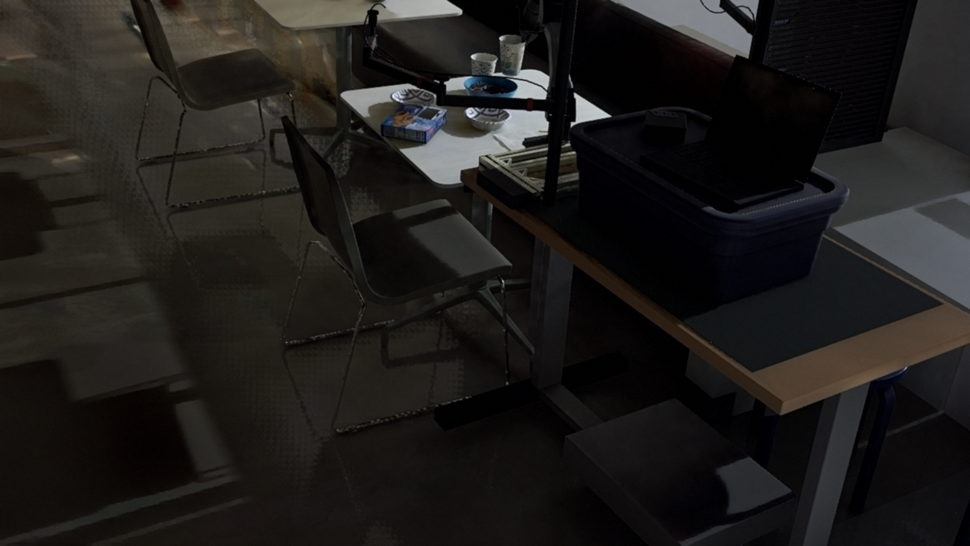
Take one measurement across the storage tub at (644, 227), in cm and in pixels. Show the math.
Actual span ~ 57.8 cm
Edge pixels: (578, 207), (814, 260)
Span in the image = sqrt((814 - 578)**2 + (260 - 207)**2) = 242 px
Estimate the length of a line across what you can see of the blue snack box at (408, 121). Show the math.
Actual span ~ 17.0 cm
Edge pixels: (386, 118), (441, 127)
Span in the image = sqrt((441 - 386)**2 + (127 - 118)**2) = 56 px
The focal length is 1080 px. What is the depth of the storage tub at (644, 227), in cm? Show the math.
Distance from the camera = focal length * actual span / span in the image = 1080 * 57.8 / 242 = 258.0 cm
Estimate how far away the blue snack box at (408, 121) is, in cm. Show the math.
Distance from the camera = focal length * actual span / span in the image = 1080 * 17.0 / 56 = 327.9 cm
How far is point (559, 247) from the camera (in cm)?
259.0
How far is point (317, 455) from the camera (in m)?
3.136
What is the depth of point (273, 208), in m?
4.467
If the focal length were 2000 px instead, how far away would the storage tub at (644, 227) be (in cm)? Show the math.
Distance from the camera = focal length * actual span / span in the image = 2000 * 57.8 / 242 = 477.7 cm
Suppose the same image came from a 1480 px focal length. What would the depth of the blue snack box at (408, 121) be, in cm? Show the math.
Distance from the camera = focal length * actual span / span in the image = 1480 * 17.0 / 56 = 449.3 cm
